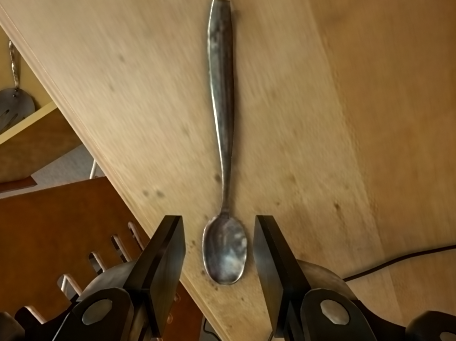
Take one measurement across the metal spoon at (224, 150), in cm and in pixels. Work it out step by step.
Real size ≈ 21.0 cm
Endpoints: (224, 0), (224, 285)
Apparent size = 285 − 0 = 285 px
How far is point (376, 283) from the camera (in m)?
0.174
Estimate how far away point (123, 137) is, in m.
0.135
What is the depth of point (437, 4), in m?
0.115
